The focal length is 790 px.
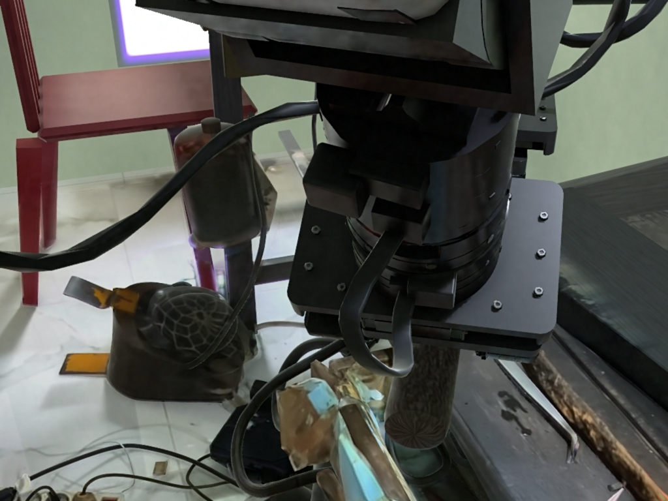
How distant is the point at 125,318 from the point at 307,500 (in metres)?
0.568

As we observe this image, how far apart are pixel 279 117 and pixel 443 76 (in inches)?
6.92

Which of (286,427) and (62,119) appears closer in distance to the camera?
(286,427)

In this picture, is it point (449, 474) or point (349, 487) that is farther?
point (449, 474)

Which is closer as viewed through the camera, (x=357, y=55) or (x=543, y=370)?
(x=357, y=55)

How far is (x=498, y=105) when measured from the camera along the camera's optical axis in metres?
0.186

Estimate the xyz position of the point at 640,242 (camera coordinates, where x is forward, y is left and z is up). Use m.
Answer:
(0.569, -0.221, 0.006)

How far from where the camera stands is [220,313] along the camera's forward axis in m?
1.492

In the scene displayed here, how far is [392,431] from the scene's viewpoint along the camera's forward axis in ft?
1.134

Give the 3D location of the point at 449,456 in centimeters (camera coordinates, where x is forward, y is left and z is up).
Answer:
(55.2, -8.0, -14.4)

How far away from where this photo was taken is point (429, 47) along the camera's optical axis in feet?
0.486

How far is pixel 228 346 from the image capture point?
151.7 cm

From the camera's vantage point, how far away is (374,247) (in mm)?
228

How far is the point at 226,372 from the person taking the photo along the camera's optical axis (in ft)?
4.718

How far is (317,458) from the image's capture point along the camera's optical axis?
54.4 cm

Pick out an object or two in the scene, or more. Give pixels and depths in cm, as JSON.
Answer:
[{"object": "dark red seat", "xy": [146, 89], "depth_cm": 173.6}, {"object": "dark hose", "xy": [330, 348], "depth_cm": 74.8}, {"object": "tweezers", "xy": [528, 386], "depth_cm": 49.9}]

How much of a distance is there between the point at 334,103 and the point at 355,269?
4.27 inches

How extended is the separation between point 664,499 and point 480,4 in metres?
0.347
